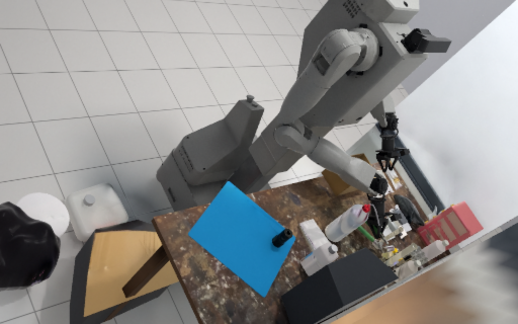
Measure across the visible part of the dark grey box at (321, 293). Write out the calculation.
True span: about 38.2 cm
Endpoints: (286, 312), (383, 262)
Apparent span = sqrt((383 - 286)^2 + (312 - 262)^2) = 109 px
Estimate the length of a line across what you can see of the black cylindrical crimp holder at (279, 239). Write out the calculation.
True span: about 8.7 cm
Endpoints: (273, 244), (291, 231)
Apparent span = sqrt((291 - 273)^2 + (244 - 231)^2) = 22 px
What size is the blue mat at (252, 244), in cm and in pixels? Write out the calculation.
True span: about 34.5 cm
Endpoints: (207, 207), (280, 267)
Apparent span = sqrt((280 - 207)^2 + (267 - 207)^2) = 94 px
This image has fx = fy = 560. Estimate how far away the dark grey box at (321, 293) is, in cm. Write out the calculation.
Depth = focal length * true span / apparent span = 560 * 38.2 / 109 = 196.3 cm
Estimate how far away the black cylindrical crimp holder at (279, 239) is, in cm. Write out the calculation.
Depth = focal length * true span / apparent span = 560 * 8.7 / 22 = 221.5 cm
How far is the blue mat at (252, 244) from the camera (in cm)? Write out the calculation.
Depth = focal length * true span / apparent span = 560 * 34.5 / 94 = 205.5 cm
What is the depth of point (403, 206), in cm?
265.6
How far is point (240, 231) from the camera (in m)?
2.063
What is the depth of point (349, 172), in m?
2.251
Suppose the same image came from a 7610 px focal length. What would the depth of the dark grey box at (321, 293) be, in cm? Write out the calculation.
Depth = focal length * true span / apparent span = 7610 * 38.2 / 109 = 2667.0 cm
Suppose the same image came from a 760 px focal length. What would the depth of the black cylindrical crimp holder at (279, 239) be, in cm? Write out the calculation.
Depth = focal length * true span / apparent span = 760 * 8.7 / 22 = 300.5 cm
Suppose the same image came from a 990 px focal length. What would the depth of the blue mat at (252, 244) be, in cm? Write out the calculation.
Depth = focal length * true span / apparent span = 990 * 34.5 / 94 = 363.4 cm
